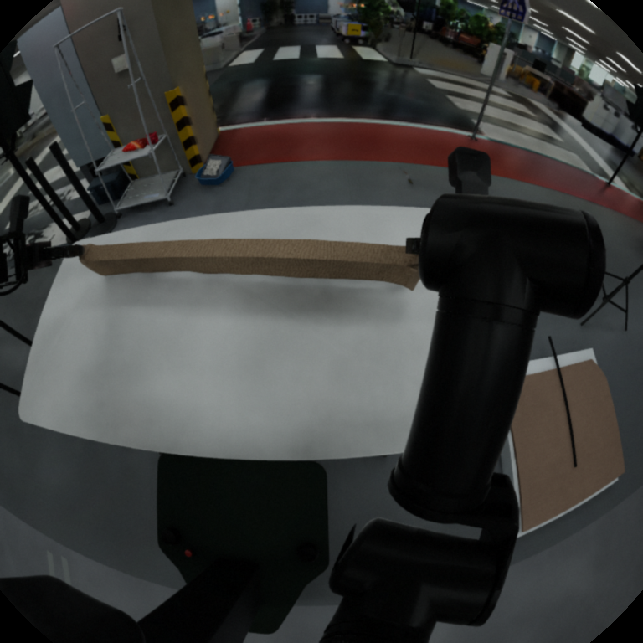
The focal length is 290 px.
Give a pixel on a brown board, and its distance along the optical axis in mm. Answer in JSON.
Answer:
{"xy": [548, 429], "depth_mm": 1050}

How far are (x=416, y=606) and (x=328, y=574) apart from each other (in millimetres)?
1193

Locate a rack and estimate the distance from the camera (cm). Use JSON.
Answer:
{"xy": [152, 148], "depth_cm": 148.8}

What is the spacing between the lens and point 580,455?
3.171 ft

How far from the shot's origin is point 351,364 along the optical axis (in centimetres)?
52.9

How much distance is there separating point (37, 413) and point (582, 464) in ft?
7.275

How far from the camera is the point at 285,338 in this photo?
552 mm

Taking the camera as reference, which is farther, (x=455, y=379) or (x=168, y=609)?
(x=168, y=609)

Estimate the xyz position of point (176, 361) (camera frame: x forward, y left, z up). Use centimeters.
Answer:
(52.9, 29.3, -8.0)

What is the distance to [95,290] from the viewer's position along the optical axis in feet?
2.001

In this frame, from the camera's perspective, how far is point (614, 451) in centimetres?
93.5

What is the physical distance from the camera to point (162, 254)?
1.739 feet

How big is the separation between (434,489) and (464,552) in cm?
6.1

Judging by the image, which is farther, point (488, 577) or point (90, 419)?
point (90, 419)

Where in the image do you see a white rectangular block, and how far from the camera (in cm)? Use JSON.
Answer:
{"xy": [509, 469], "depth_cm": 102.4}

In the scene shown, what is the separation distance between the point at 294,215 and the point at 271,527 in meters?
0.937

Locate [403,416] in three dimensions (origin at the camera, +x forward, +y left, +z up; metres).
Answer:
(0.484, -0.148, -0.170)

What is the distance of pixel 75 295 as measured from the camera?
605mm

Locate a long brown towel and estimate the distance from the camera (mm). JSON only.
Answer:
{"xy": [124, 256], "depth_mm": 533}

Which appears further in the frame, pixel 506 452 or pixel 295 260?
pixel 506 452

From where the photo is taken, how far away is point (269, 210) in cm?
71.2
